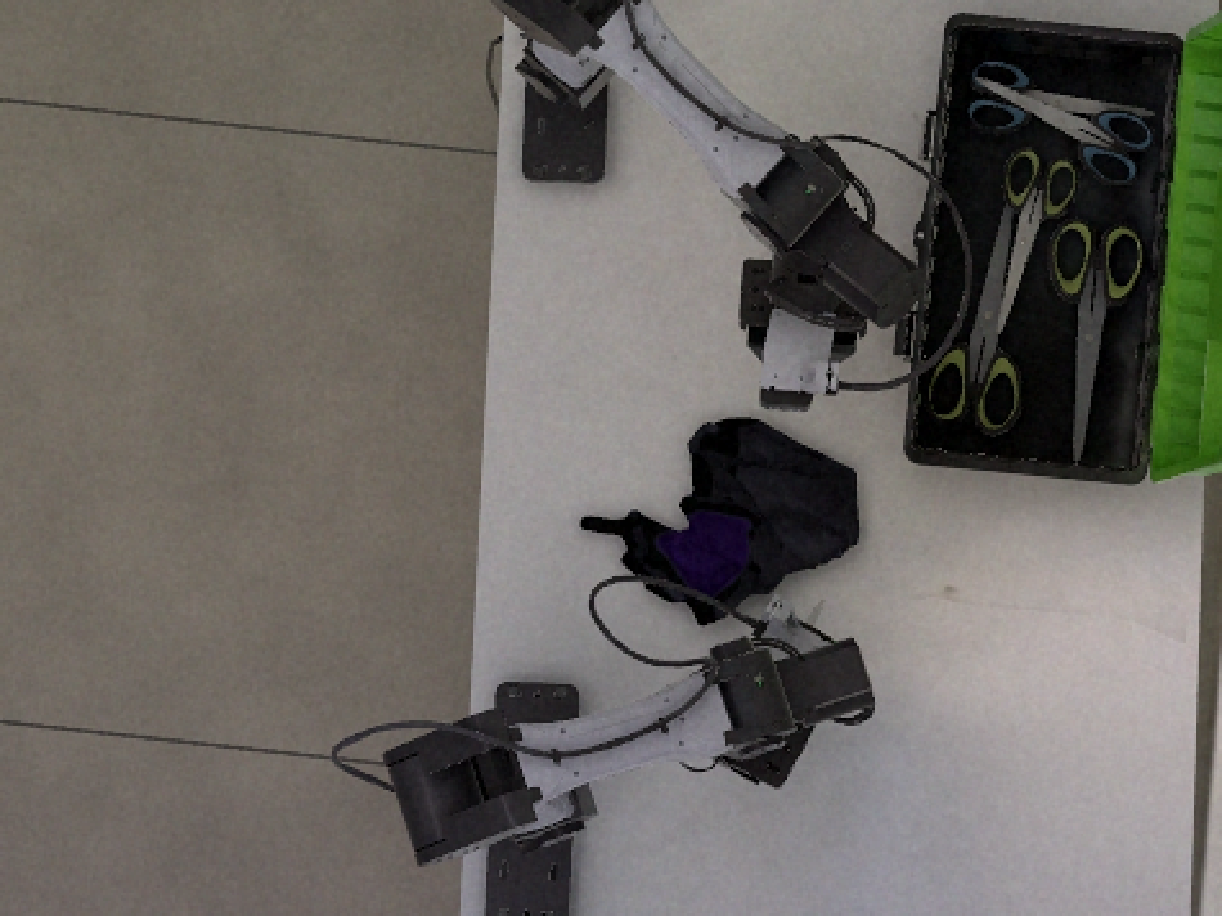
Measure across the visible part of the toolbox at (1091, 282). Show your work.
Real size ≈ 37.8 cm
Endpoints: (1076, 480), (1111, 28)
Apparent size = √((1111 - 1076)² + (480 - 28)²) = 453 px
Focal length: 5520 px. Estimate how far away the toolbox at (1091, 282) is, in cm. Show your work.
Depth = focal length · real size / apparent size = 5520 · 37.8 / 453 = 460.6 cm
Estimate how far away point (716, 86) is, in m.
4.22
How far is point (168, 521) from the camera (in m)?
5.30
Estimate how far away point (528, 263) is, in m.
4.61
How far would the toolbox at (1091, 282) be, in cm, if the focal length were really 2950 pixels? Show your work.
Depth = focal length · real size / apparent size = 2950 · 37.8 / 453 = 246.2 cm
